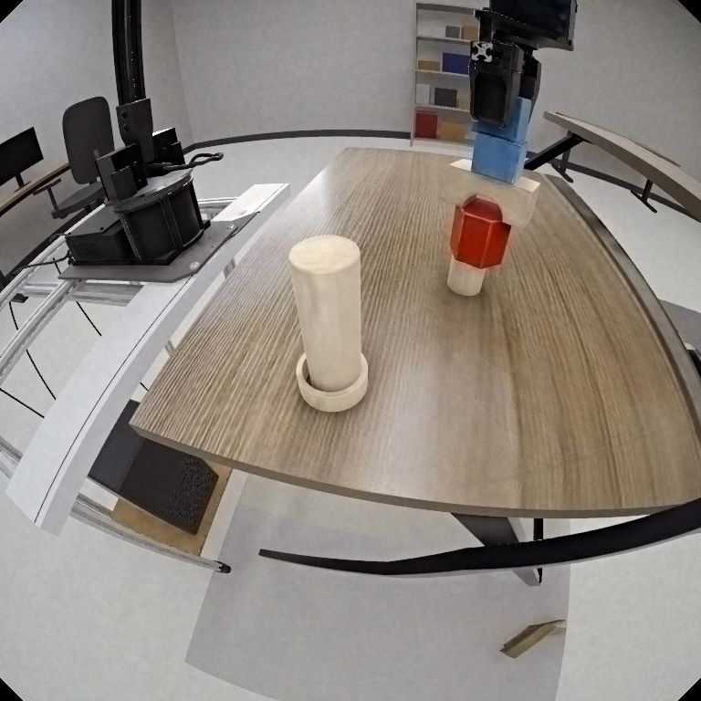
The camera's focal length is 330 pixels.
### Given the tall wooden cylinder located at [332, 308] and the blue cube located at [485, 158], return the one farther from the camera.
The blue cube.

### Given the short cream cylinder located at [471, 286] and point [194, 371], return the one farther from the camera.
The short cream cylinder located at [471, 286].

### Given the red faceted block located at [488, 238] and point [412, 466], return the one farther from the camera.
The red faceted block located at [488, 238].

